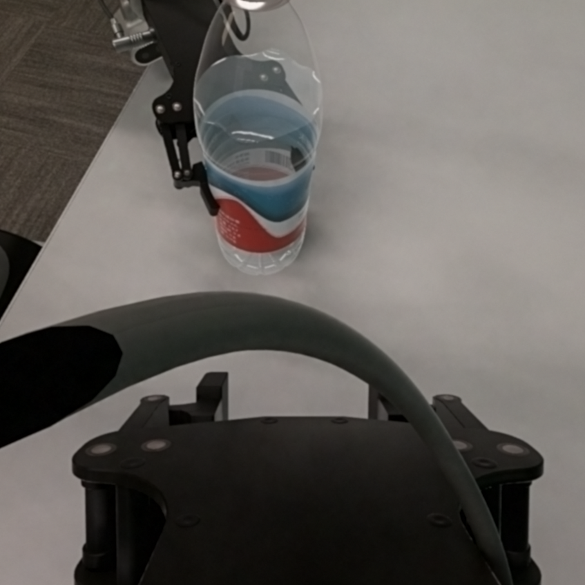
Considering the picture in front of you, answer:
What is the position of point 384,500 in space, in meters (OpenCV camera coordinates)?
(0.014, 0.032, 0.078)

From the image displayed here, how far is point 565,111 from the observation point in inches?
17.68

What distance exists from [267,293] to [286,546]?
0.983 ft

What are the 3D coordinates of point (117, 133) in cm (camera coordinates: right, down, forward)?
(-15.5, -14.1, 42.2)

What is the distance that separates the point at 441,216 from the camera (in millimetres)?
396

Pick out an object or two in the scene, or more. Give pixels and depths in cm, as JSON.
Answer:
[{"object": "clear water bottle", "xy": [259, 155], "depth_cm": 23.9}]

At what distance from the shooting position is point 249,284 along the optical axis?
36.6cm

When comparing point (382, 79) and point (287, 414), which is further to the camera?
point (382, 79)

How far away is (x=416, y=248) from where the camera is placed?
1.258 ft

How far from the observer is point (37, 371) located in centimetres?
1.7

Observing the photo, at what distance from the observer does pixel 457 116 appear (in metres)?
0.442

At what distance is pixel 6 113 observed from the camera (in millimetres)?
1391

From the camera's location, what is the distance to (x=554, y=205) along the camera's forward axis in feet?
1.328

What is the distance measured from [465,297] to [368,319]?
3.02 inches

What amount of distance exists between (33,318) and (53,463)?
0.338ft

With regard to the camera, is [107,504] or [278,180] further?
[278,180]

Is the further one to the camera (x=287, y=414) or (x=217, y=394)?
(x=287, y=414)

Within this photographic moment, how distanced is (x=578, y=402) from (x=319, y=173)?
0.257 m
